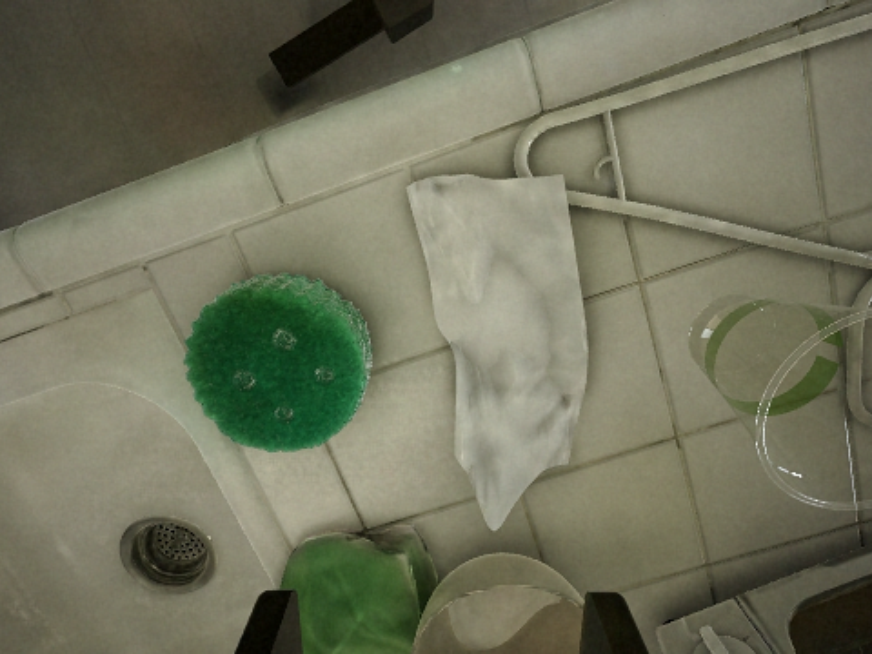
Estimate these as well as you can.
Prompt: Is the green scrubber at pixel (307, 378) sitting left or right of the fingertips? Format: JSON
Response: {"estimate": "left"}

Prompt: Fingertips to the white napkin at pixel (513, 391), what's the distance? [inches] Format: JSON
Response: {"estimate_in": 9.0}

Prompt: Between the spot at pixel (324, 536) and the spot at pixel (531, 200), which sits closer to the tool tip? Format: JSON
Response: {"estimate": "spot at pixel (531, 200)"}

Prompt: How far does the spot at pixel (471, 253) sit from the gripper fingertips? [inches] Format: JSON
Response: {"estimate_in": 8.7}

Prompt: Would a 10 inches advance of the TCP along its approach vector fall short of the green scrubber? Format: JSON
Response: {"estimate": false}

